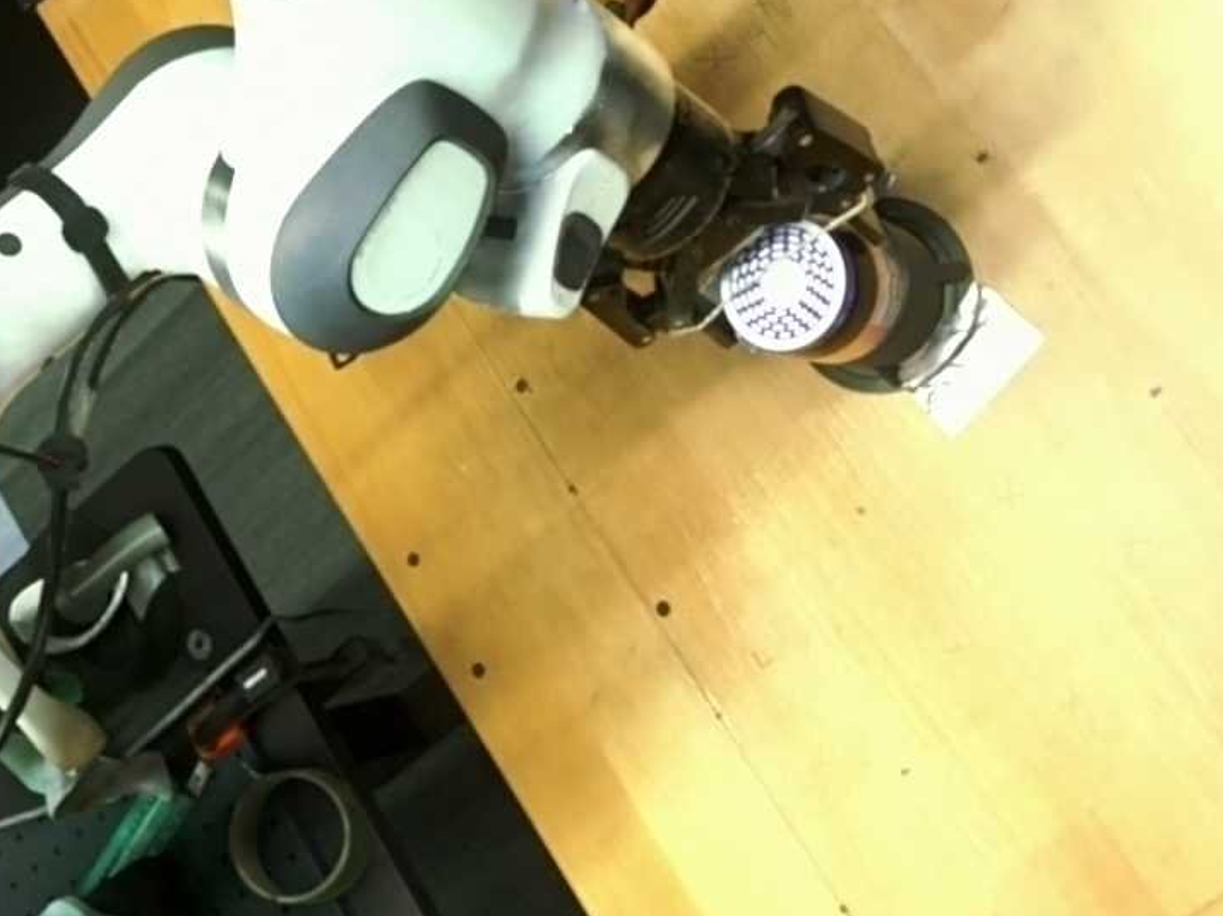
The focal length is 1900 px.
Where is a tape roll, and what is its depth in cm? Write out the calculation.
Location: (351, 865)
Opposite edges: (231, 826), (371, 844)
Size in the image = sqrt((371 - 231)^2 + (844 - 826)^2) = 141 px
True size ≈ 9.0 cm
Depth = focal length * true size / size in the image = 1900 * 9.0 / 141 = 121.3 cm
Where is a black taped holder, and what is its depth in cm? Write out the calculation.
Location: (949, 312)
Opposite edges: (842, 387), (966, 251)
Size in the image = sqrt((966 - 842)^2 + (387 - 251)^2) = 184 px
True size ≈ 9.8 cm
Depth = focal length * true size / size in the image = 1900 * 9.8 / 184 = 101.2 cm
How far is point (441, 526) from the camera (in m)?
1.16
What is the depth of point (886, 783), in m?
1.04
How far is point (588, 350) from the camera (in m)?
1.11
